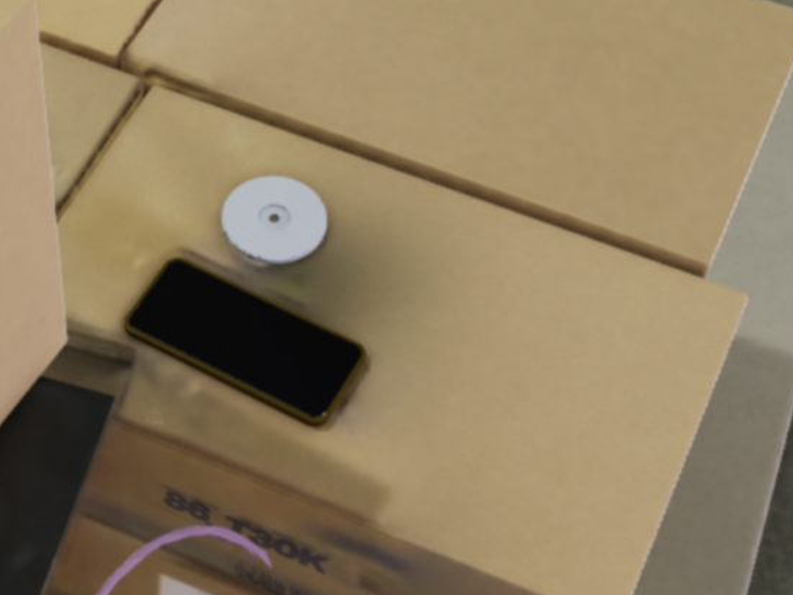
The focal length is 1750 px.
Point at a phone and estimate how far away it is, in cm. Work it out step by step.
Location: (264, 361)
Edges: (144, 290), (347, 391)
Span in pixels = √((347 − 144)² + (391 − 290)²) = 227 px
True span ≈ 16.7 cm
Distance = focal length × true span ÷ span in pixels = 1750 × 16.7 ÷ 227 = 128.7 cm
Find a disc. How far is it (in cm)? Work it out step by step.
Location: (307, 222)
Edges: (221, 220), (327, 220)
Span in pixels = 327 − 221 = 106 px
True span ≈ 8.0 cm
Distance = focal length × true span ÷ span in pixels = 1750 × 8.0 ÷ 106 = 132.1 cm
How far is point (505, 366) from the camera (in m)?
1.253
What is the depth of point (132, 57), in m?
1.413
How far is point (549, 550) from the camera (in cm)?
116.8
